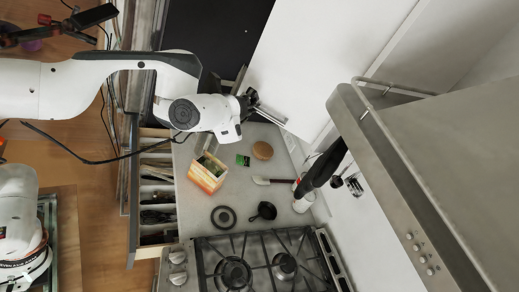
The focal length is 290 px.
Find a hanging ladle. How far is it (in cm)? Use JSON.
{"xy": [338, 181], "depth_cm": 104.5}
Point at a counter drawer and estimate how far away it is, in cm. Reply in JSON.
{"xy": [153, 251], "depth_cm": 113.3}
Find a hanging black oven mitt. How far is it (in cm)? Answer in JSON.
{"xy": [320, 167], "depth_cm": 79.0}
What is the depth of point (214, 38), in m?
1.252
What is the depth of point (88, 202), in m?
1.915
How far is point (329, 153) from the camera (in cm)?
80.8
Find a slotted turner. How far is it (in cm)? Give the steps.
Position in the image: (356, 196)
Edges: (351, 174), (365, 198)
Span in pixels = sqrt((365 - 351)^2 + (198 - 174)^2) = 28 px
Real span: about 9.5 cm
Depth = focal length * real span / span in pixels = 290 * 9.5 / 28 = 98.4 cm
